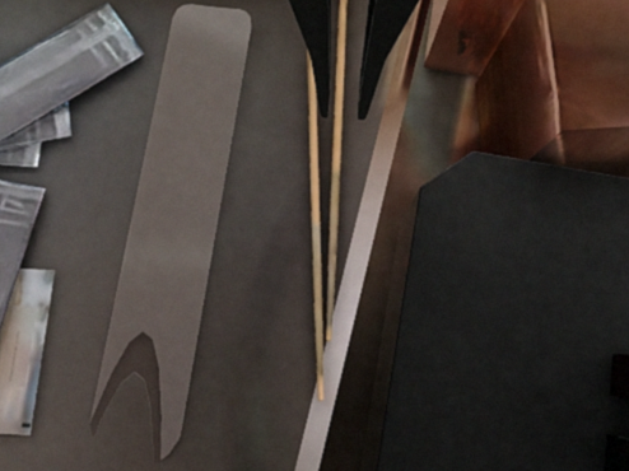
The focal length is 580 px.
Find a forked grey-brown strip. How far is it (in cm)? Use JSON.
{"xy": [162, 199], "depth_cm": 36.2}
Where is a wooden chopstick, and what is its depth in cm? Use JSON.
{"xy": [341, 7], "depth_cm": 38.7}
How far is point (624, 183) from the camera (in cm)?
76.6
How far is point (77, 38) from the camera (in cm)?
38.2
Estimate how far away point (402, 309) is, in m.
0.731
